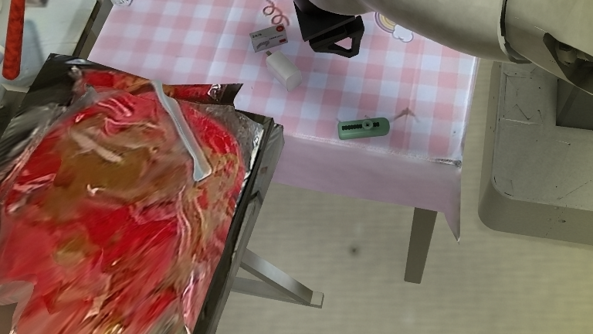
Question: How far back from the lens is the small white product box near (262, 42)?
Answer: The camera is 0.897 m from the small white product box near (262, 42).

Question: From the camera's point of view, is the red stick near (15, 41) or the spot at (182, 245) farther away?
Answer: The red stick near (15, 41) lies farther out.

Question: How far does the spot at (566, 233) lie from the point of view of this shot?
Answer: The spot at (566, 233) sits about 1.349 m away.

